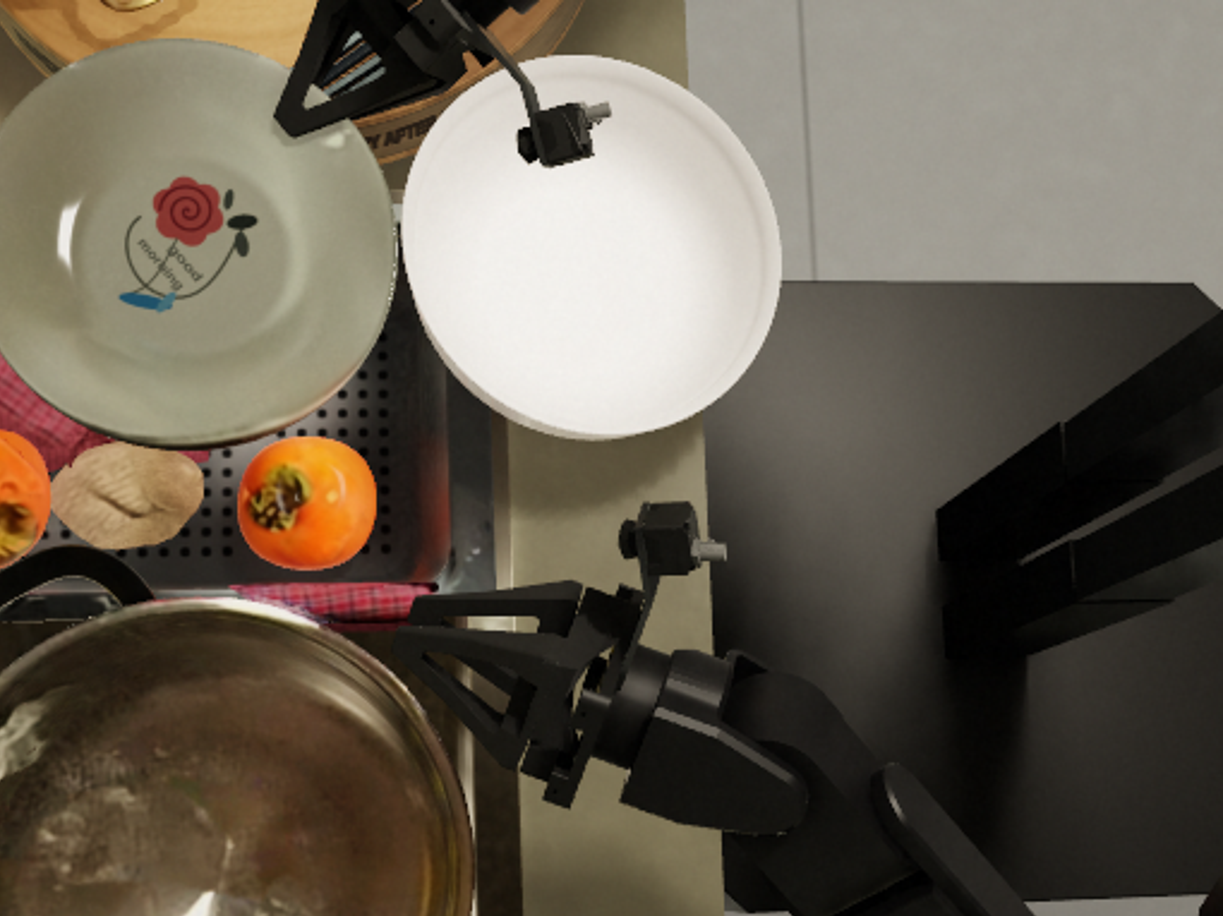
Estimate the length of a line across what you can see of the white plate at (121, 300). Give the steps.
Actual span ≈ 20.2 cm
Opposite edges: (181, 38), (181, 450)
Apparent span = 450 − 38 = 412 px
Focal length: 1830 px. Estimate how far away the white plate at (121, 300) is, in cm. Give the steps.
Depth = focal length × actual span / apparent span = 1830 × 20.2 / 412 = 89.7 cm
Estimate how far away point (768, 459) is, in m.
1.754
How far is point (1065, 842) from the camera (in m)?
1.726
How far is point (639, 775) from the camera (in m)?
0.821
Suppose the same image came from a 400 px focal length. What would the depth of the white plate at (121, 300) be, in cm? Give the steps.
Depth = focal length × actual span / apparent span = 400 × 20.2 / 412 = 19.6 cm
